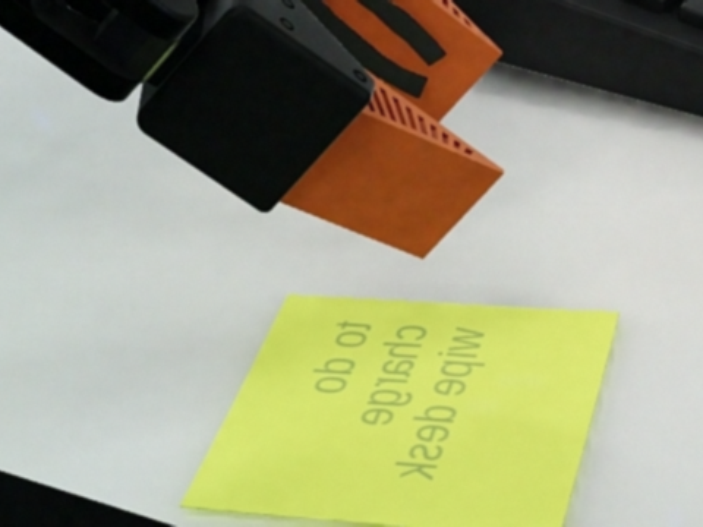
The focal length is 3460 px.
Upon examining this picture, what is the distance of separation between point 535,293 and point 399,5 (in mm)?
68

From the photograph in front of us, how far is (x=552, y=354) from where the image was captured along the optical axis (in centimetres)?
71.0

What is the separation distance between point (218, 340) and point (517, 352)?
0.067m

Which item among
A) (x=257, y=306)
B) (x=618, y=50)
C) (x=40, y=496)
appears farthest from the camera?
(x=618, y=50)

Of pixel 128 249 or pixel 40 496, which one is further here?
pixel 128 249

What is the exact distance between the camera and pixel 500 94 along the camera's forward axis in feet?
2.689

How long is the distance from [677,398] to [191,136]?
0.114 m

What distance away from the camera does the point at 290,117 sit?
25.83 inches

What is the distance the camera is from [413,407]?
0.699m

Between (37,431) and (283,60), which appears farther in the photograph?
(37,431)

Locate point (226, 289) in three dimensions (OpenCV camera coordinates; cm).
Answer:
(-2.7, 0.6, 75.5)

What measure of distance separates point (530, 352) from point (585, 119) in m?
0.106

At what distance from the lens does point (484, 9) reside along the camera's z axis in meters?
0.818

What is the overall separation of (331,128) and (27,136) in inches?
7.48

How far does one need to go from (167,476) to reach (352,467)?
0.038m

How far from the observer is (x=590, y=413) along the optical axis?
0.689 meters

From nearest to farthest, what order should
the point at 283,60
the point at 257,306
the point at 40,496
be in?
the point at 283,60 < the point at 40,496 < the point at 257,306

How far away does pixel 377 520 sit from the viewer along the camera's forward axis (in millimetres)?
665

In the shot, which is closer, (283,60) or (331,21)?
(283,60)

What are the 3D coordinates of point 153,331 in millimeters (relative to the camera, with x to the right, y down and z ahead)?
(-43, 15, 743)

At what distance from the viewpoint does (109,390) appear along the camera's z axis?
0.724m

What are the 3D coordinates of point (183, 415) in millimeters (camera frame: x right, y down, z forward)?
(-35, 31, 712)

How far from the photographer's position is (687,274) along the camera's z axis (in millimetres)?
735
